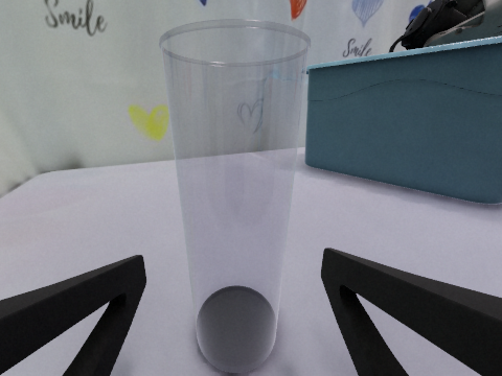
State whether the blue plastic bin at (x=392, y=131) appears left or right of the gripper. right
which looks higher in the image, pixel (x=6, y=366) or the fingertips the fingertips
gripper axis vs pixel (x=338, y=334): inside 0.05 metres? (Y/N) N
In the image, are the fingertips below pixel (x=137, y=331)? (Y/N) N
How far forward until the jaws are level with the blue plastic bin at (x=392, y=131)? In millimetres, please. 230
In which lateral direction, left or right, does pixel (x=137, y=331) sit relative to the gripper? left
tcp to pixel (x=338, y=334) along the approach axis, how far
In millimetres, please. 12
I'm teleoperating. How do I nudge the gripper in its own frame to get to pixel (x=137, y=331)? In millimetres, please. 55 to the left, 55 down, 14 forward
